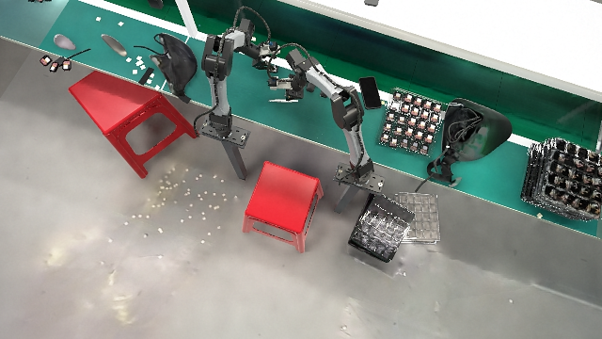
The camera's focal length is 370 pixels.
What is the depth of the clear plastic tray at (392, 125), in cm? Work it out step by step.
True span ≈ 25.3 cm
Edges: (383, 114), (439, 132)
Span in pixels = √((439 − 383)² + (132 − 114)²) = 59 px
Distance from the camera = focal length × true span ÷ span in pixels = 370 × 25.3 ÷ 59 = 158.7 cm
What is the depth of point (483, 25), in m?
1.329
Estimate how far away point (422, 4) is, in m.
1.347
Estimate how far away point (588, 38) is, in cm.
133.0
